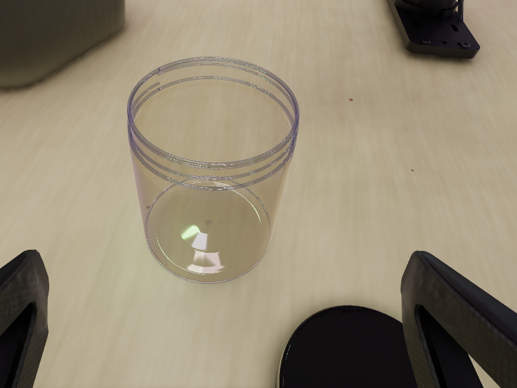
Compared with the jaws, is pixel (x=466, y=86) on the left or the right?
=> To center on pixel (x=466, y=86), the arm must translate right.
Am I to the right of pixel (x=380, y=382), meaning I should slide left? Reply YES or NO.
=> NO.
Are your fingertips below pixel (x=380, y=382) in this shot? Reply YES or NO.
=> NO.
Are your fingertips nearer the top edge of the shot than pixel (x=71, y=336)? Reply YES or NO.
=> YES.
